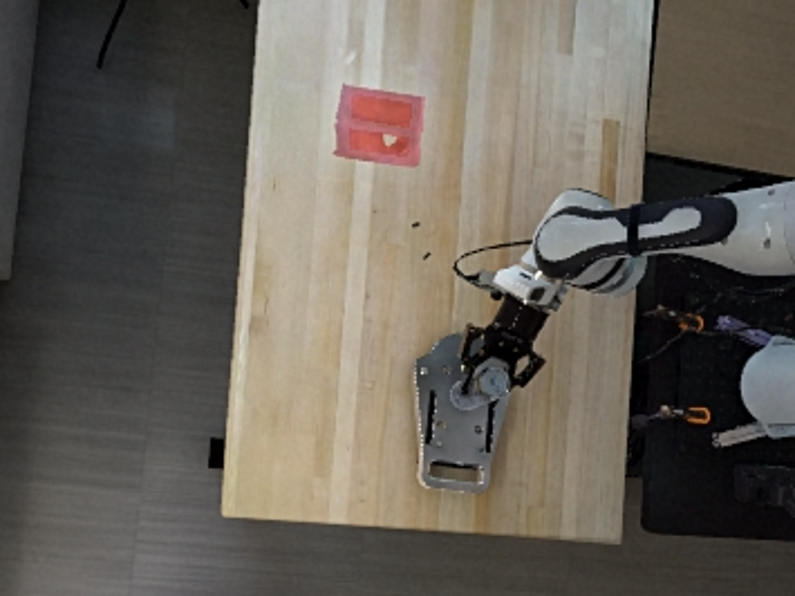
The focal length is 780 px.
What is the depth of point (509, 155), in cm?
143.8
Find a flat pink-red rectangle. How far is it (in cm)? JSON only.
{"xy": [348, 92], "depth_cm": 138.6}
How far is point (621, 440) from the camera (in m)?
1.462
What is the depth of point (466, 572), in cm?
217.7
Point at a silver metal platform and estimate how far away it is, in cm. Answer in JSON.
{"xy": [428, 377], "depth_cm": 137.2}
